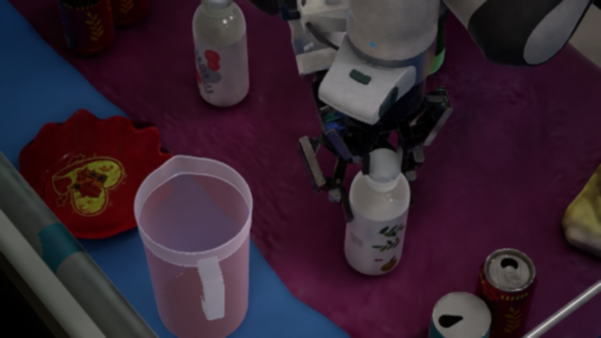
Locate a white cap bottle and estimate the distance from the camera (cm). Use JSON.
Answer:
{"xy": [225, 84], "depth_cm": 181.1}

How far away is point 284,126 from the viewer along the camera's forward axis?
1.833 m

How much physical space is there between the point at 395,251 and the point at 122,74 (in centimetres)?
45.9

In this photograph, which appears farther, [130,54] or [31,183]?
[130,54]

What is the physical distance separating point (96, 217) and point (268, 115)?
10.23 inches

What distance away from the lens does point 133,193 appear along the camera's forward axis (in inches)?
69.60

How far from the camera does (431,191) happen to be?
5.821ft

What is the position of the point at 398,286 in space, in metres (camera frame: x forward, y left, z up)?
(1.691, -0.115, -0.138)

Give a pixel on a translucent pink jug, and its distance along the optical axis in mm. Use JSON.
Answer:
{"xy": [177, 222], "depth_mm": 1627}

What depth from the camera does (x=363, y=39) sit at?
1.365 metres

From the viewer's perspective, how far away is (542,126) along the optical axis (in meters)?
1.837

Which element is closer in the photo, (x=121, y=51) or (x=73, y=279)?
(x=73, y=279)

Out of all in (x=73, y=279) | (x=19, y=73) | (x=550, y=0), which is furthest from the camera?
(x=19, y=73)

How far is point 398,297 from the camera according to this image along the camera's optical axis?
1.682 metres

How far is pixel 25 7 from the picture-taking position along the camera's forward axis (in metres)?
1.952

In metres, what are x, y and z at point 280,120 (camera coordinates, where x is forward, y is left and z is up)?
(1.839, 0.026, 0.062)

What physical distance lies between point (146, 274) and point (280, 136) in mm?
258

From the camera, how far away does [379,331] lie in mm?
1654

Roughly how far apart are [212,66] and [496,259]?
44.4cm
